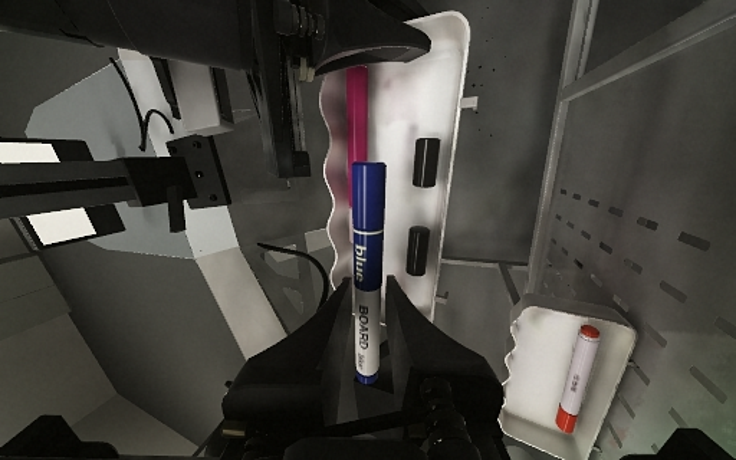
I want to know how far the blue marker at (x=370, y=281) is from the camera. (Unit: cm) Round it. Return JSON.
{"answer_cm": 11}
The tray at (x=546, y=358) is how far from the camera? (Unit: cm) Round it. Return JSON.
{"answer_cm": 25}
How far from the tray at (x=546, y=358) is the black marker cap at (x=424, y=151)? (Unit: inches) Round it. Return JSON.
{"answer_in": 11}
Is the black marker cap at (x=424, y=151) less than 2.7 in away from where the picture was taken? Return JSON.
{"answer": false}
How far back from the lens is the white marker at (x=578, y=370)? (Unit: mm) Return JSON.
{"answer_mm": 221}
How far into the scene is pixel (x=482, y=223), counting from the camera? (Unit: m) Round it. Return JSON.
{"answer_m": 0.77}
